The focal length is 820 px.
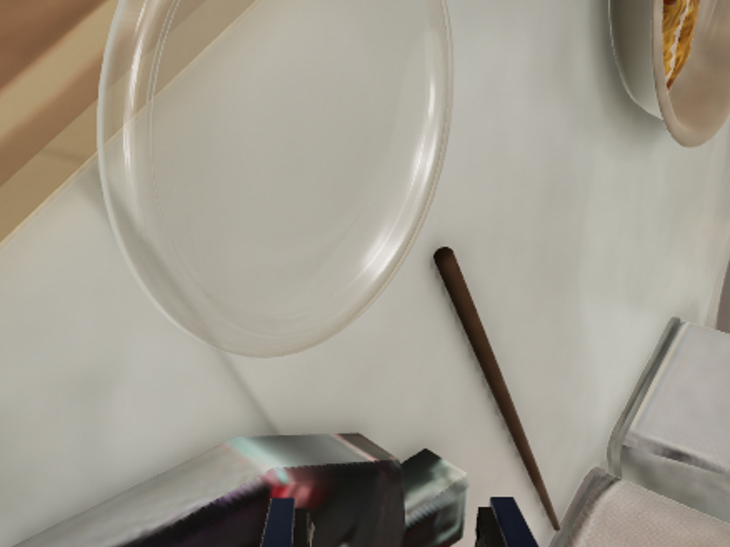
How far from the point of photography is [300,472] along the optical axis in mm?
226

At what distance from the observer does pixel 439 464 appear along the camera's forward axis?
31.2 centimetres

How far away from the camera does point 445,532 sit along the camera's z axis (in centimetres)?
29.7

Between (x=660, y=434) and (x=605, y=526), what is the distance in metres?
0.072

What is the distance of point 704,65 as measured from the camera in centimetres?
45.9

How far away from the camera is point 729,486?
1.576ft

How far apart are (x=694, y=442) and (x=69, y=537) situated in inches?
16.18

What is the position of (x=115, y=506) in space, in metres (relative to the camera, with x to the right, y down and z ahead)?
(-0.060, 0.056, 0.195)

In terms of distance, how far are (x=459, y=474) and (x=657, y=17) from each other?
7.69 inches

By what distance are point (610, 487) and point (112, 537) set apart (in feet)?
1.207

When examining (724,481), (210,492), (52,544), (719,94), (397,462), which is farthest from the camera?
(724,481)

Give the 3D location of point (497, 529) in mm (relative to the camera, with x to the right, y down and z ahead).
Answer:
(19, 37, 119)

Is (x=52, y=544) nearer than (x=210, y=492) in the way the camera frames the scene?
Yes

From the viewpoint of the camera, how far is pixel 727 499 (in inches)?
19.22

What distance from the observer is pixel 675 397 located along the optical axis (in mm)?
519

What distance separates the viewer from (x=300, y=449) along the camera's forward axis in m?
0.241

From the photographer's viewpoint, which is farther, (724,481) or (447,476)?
(724,481)
